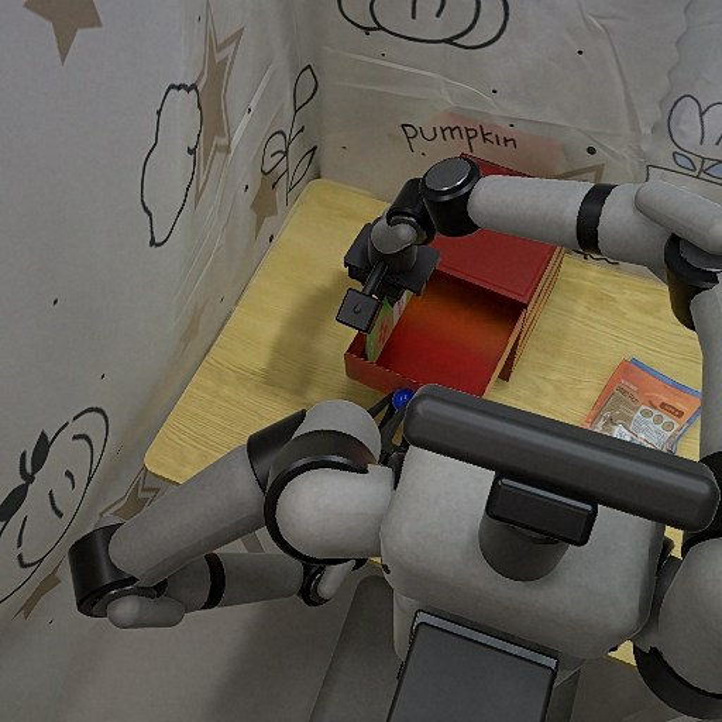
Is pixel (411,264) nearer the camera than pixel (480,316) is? Yes.
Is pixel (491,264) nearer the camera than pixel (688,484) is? No.
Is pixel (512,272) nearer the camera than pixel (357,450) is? No.
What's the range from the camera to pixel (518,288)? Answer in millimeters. Approximately 1093mm.
